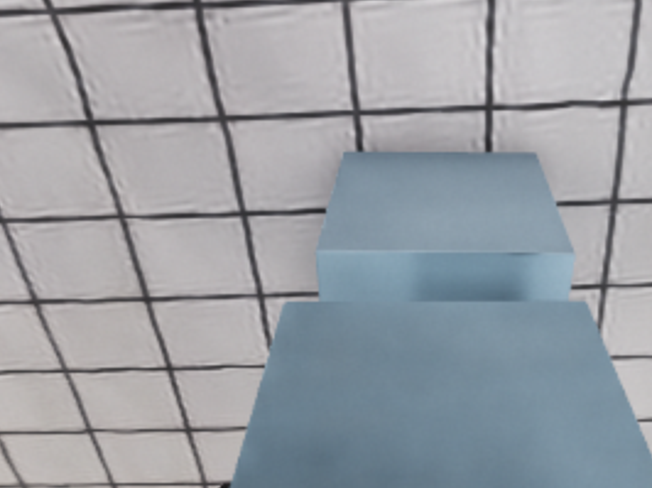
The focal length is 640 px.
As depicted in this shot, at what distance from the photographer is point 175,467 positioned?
334 mm

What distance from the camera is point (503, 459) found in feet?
0.335

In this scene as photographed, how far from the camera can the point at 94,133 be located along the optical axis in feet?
0.807

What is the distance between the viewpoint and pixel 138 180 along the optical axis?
0.254 meters

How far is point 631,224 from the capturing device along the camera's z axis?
0.232 metres

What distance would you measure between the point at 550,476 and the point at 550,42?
154 millimetres

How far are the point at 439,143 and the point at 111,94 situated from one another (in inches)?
4.56

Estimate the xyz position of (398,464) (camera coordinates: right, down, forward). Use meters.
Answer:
(0.012, 0.036, 0.104)

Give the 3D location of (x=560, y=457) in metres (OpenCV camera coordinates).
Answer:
(0.039, 0.035, 0.101)

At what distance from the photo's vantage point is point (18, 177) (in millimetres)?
261

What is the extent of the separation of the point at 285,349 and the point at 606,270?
164 millimetres

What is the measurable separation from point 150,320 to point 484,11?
7.25 inches

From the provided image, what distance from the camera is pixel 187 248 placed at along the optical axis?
26.6 cm

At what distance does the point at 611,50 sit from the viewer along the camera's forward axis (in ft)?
0.665

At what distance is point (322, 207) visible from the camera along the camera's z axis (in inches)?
9.79

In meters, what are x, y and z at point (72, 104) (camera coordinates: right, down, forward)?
(-0.086, -0.049, 0.242)
